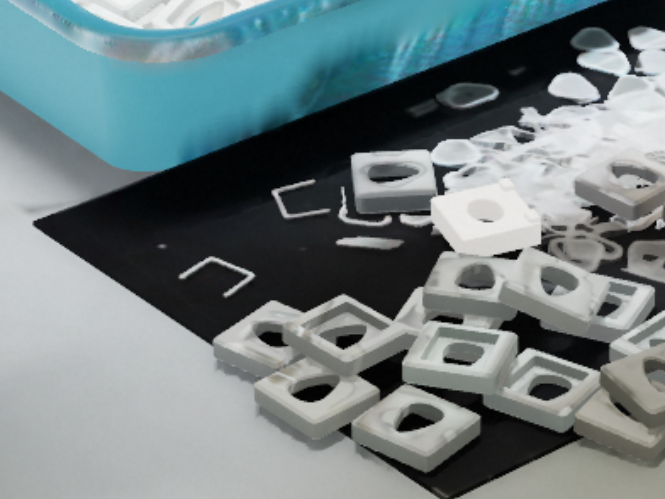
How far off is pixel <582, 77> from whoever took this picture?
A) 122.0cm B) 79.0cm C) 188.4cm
A)
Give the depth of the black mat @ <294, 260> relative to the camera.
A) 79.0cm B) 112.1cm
B)
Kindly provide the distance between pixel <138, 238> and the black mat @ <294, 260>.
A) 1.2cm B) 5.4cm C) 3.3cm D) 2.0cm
B)
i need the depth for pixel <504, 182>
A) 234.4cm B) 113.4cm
B)
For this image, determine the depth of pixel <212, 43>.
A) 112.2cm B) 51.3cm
A)
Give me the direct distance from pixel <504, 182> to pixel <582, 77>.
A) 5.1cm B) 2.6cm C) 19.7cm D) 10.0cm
D)
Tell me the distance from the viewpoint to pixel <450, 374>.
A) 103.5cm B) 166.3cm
A)
